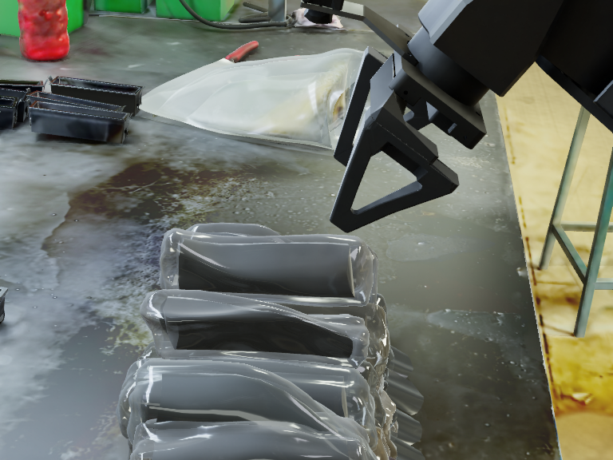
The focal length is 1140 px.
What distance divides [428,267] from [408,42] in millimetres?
536

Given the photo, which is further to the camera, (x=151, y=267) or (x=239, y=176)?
(x=239, y=176)

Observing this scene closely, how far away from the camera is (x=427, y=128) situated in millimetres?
1601

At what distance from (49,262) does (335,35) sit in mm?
938

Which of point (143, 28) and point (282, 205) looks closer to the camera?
point (282, 205)

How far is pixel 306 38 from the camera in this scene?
1.975 metres

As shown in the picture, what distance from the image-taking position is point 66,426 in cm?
94.3

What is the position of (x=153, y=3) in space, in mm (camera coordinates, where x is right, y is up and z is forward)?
(-287, 425, 2144)

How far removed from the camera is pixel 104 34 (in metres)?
1.951

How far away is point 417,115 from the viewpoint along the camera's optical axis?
30.62 inches

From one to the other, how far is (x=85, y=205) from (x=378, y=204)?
0.711 meters

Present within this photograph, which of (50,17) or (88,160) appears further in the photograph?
(50,17)

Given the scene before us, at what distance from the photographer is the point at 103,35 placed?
1947 mm

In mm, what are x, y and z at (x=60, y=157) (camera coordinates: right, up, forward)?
(-314, 92, 1457)

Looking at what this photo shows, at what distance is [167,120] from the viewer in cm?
159.3

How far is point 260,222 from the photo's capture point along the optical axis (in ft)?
4.293

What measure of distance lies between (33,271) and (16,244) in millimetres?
68
